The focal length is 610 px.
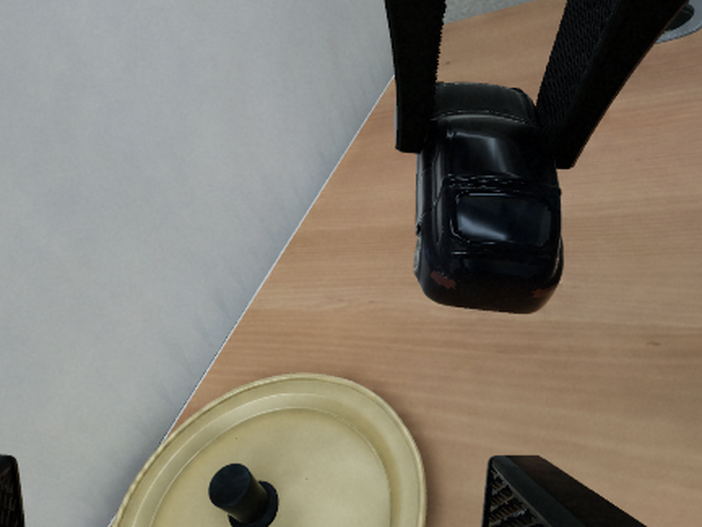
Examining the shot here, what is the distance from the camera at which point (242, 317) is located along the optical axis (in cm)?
42.1

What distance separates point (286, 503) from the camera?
0.922ft

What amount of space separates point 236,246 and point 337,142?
163 mm

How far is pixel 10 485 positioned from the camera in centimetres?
6.7

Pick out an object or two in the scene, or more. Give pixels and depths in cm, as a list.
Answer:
- gold pot lid (270, 521): 27.6 cm
- black toy car (465, 189): 12.0 cm

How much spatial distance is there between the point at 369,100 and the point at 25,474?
0.437 m

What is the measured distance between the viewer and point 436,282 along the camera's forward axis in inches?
4.71

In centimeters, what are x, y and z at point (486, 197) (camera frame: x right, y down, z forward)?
(2.5, -1.2, 11.9)

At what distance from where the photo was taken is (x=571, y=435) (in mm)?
274

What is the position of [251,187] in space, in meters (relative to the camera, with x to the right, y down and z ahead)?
(-0.073, -0.054, 0.436)

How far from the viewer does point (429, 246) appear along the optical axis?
0.121m

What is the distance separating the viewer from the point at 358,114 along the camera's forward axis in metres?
0.570

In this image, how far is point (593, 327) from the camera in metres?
0.313

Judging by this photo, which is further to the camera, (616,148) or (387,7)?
(616,148)

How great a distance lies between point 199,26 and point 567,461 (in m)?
0.328

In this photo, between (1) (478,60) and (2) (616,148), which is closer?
(2) (616,148)

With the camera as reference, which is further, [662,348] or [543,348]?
[543,348]

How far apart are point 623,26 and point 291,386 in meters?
0.261
